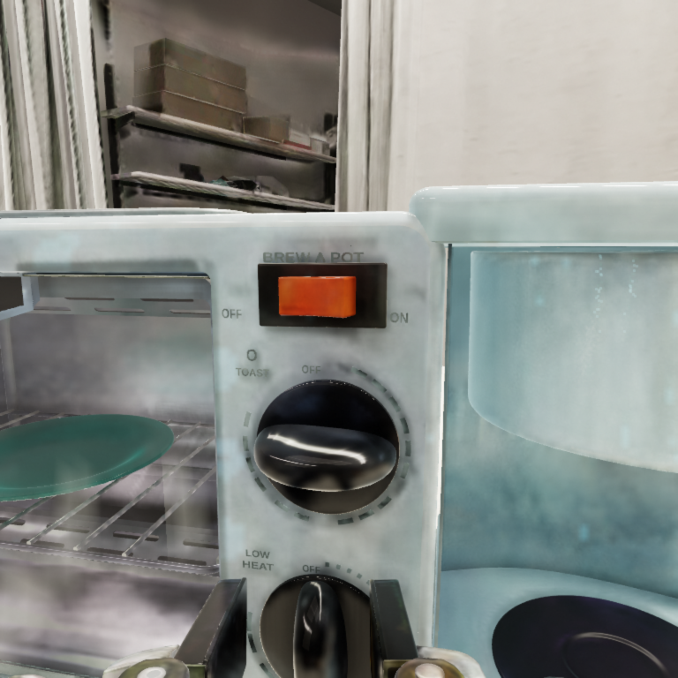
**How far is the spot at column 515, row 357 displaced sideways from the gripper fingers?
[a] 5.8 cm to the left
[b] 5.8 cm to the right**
b

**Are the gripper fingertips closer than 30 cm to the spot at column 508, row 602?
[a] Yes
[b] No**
a

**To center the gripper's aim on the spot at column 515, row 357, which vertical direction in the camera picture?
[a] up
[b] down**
a

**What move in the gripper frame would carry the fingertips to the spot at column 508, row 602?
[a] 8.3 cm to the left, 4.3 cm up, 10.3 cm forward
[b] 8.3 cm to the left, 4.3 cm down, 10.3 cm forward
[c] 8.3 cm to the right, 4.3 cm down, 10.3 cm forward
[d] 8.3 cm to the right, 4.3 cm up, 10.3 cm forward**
c

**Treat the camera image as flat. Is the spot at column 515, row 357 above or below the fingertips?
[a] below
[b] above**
b

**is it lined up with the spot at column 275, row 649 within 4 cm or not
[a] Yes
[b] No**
a

